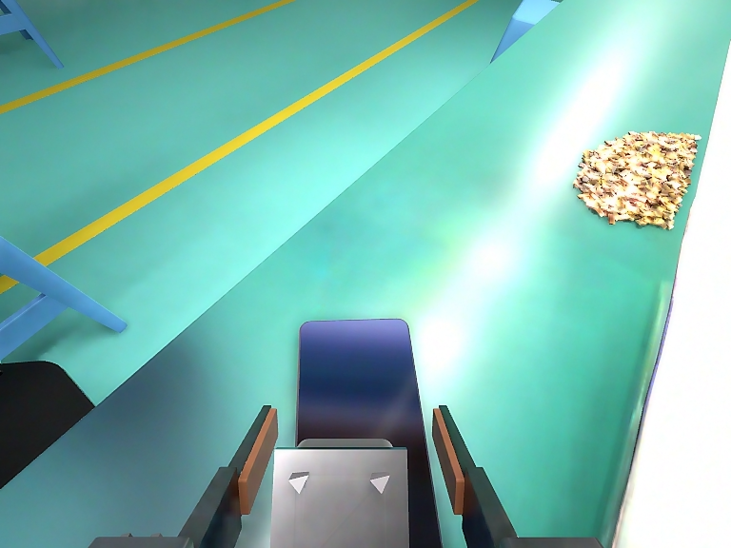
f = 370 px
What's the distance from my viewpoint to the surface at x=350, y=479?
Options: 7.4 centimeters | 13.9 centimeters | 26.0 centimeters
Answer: 7.4 centimeters
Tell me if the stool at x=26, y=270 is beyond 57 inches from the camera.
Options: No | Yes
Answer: No
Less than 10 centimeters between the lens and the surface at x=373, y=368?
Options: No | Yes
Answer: No
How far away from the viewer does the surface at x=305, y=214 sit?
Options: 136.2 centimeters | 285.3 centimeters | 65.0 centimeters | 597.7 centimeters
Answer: 136.2 centimeters
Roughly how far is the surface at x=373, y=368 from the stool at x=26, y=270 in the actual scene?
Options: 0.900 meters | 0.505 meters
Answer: 0.900 meters
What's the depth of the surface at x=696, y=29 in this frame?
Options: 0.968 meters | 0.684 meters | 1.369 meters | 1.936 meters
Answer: 0.684 meters
